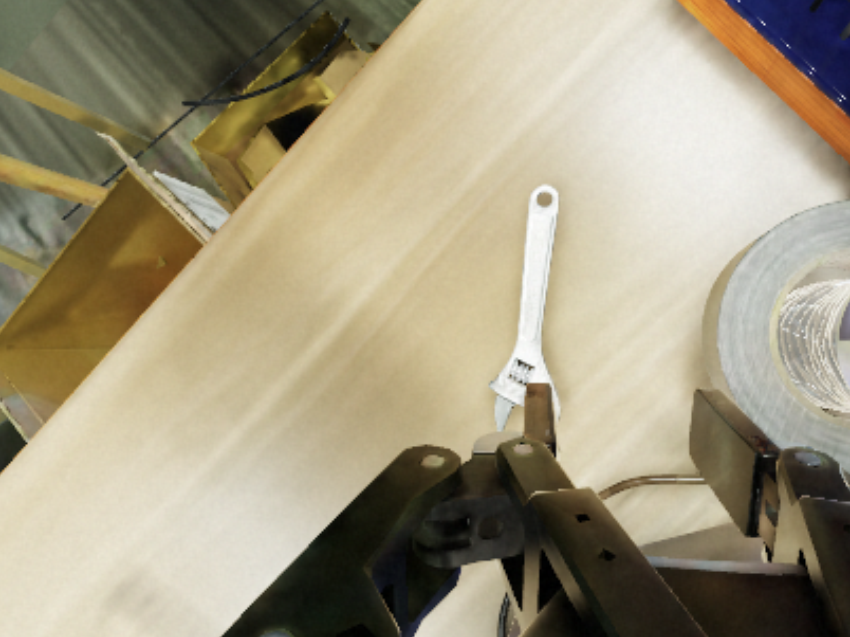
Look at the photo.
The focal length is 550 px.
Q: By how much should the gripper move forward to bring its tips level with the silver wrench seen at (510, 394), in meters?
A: 0.144
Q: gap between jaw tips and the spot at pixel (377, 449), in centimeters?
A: 22.0
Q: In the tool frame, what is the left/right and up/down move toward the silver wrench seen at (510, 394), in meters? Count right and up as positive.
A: -0.033, -0.059
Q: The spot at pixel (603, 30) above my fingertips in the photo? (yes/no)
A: yes
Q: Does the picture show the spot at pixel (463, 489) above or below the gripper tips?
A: below
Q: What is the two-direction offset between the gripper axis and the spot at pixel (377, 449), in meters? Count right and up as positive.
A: -0.115, -0.102
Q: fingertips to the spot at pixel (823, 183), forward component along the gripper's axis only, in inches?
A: 6.5
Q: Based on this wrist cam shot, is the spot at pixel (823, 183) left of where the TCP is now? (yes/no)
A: no
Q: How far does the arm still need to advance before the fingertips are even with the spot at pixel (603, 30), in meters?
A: 0.214
